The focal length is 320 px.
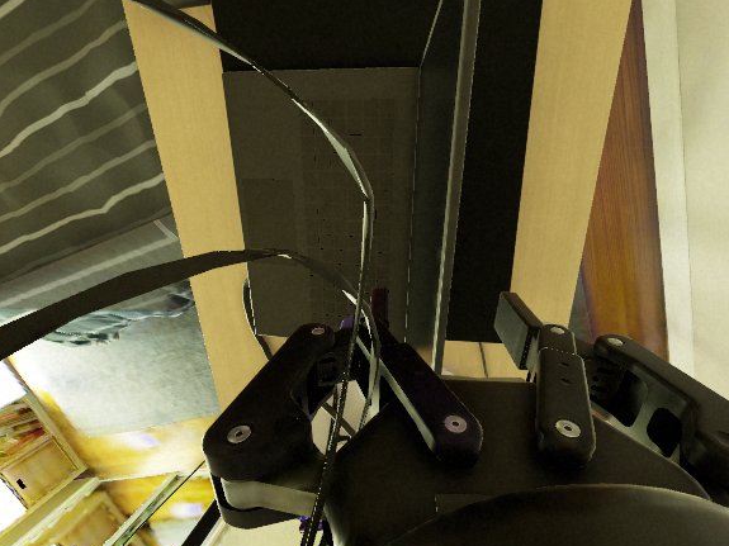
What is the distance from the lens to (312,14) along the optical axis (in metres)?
0.380

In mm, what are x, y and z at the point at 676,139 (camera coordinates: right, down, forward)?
(1019, -424, 1021)

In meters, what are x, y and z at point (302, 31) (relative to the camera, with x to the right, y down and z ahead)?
(-0.065, -0.263, 0.386)

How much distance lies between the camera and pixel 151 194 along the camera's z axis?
4.081 ft

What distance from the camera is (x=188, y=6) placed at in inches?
19.29

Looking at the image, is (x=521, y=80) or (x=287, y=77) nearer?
(x=521, y=80)

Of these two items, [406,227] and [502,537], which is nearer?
[502,537]

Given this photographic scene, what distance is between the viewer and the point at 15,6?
1.164m

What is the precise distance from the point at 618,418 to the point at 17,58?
5.934 ft

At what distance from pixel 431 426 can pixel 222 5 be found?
19.61 inches

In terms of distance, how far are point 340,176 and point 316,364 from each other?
0.322 metres

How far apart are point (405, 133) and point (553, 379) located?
34.1cm

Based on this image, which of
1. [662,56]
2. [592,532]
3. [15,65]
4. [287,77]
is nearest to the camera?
[592,532]

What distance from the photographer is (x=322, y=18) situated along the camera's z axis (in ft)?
1.241

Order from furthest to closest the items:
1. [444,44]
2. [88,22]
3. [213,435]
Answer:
[88,22] > [444,44] > [213,435]

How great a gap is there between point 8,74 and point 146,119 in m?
0.518

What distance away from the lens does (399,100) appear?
36.5 cm

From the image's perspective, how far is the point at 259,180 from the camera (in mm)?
428

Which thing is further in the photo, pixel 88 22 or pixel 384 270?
pixel 88 22

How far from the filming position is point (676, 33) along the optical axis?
953mm

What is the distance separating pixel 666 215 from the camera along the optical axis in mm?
1136

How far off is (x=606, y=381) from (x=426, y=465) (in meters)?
0.085

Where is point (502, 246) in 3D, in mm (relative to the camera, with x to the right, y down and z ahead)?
(173, -30, 390)
